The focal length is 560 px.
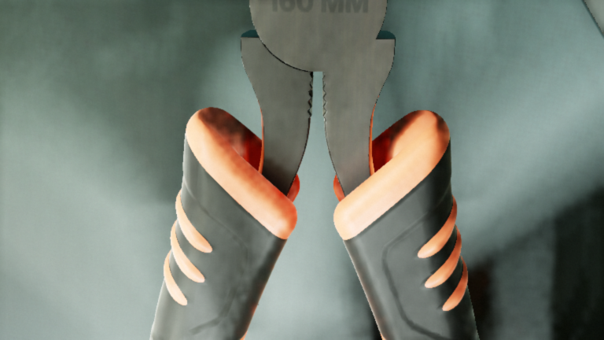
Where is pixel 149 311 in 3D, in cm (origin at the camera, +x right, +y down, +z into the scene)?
(-3.5, 3.3, 13.0)

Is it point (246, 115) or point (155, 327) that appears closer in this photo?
point (155, 327)

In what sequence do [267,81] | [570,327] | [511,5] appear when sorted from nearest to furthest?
[267,81]
[511,5]
[570,327]

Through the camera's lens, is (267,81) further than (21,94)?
No

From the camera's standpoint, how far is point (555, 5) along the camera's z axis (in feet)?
0.347

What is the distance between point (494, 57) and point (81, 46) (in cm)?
8.1

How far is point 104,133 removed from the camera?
11.6 centimetres

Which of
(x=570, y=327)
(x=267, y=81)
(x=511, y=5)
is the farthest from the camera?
(x=570, y=327)

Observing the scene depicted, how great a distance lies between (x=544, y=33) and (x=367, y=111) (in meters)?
0.058

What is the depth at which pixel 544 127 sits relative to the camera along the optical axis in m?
0.114

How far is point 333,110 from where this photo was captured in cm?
6.8

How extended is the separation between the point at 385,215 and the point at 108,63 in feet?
0.229

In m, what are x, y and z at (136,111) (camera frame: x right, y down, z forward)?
(-0.034, -0.012, 0.114)

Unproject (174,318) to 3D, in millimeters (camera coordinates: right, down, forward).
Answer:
(-17, 20, 76)

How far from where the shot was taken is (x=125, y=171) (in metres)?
0.118

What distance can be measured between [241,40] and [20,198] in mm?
79

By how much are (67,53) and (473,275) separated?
0.097 metres

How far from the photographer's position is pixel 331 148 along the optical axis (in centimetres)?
7.0

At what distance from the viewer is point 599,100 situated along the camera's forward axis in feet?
0.366

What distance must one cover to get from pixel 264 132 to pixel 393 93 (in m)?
0.049

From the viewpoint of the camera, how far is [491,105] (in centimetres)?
11.2

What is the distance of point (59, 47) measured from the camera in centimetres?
11.0
